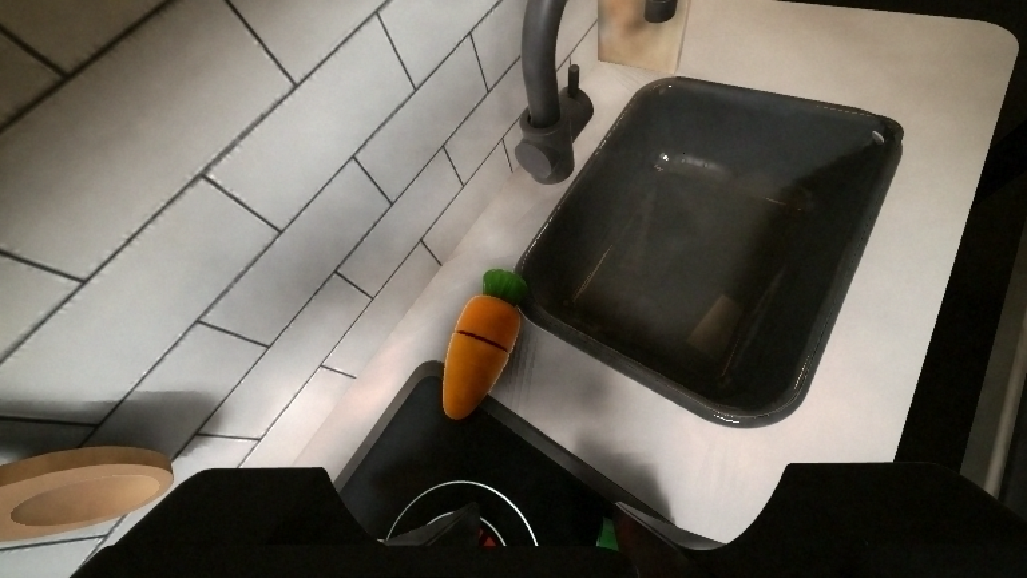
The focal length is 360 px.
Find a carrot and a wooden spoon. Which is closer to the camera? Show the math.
Carrot: pixel (474, 359), depth ~ 19.8 cm
Wooden spoon: pixel (34, 495), depth ~ 11.2 cm
Compare the depths: 11.2 < 19.8
Closer to the camera: wooden spoon
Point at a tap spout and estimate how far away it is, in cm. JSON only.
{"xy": [543, 32], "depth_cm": 19.3}
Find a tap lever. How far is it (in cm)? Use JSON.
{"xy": [573, 68], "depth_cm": 24.3}
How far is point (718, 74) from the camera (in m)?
0.292
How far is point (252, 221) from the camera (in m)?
0.151
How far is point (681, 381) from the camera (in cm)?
24.9
